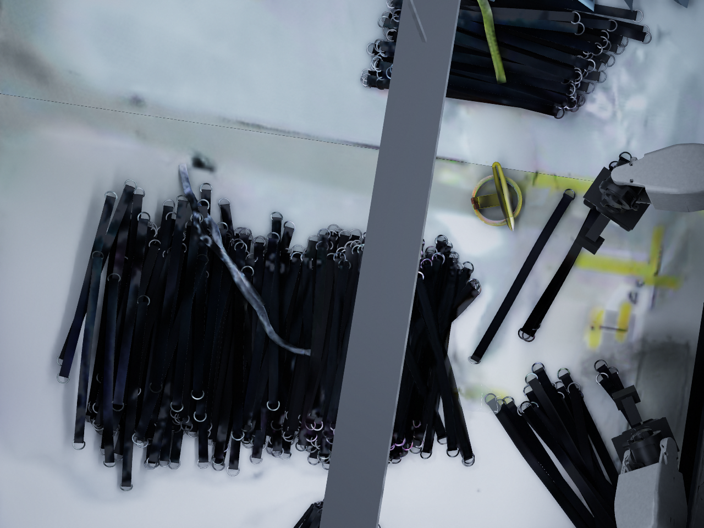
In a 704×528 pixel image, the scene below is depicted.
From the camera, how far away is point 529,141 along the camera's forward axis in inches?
177.67

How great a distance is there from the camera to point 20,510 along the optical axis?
4.548 m

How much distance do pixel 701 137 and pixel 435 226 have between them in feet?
1.666

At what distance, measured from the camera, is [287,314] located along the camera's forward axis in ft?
14.850

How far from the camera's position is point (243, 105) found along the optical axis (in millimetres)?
4566

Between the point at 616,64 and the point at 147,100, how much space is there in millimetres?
864

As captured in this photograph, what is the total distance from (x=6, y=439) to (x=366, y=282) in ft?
4.029

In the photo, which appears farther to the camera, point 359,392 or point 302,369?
point 302,369

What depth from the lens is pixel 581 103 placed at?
4500 mm

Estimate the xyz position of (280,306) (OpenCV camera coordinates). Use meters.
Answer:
(-0.131, 0.077, 4.514)

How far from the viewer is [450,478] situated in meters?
4.481

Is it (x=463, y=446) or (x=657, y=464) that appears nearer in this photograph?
(x=657, y=464)

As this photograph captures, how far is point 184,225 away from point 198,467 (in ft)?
1.462

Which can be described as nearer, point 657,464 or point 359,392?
point 359,392

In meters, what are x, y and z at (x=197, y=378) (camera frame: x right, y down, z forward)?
(-0.279, 0.207, 4.487)

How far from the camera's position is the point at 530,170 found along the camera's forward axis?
14.792 ft

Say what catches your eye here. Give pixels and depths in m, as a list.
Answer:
- bluish-grey strip [221,252]: 4.498 m
- black strap [581,507]: 4.451 m

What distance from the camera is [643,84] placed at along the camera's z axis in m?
4.502
